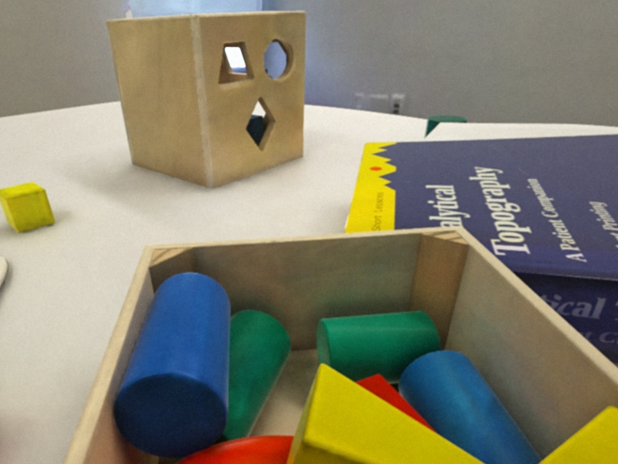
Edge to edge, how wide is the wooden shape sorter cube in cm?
Approximately 19.3 cm.
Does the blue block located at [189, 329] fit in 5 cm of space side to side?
yes
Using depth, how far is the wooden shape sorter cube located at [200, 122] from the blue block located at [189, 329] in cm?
~31.2 cm
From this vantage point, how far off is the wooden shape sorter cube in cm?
38.9 cm.
